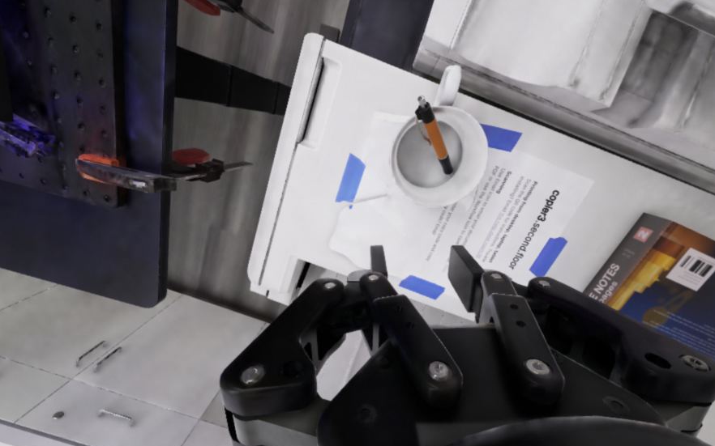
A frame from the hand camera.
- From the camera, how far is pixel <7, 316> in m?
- 1.190m
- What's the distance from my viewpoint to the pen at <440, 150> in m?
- 0.290m
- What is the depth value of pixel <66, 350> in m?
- 1.136m
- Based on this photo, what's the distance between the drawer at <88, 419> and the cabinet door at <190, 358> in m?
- 0.334m
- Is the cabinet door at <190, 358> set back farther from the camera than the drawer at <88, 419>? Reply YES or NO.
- YES
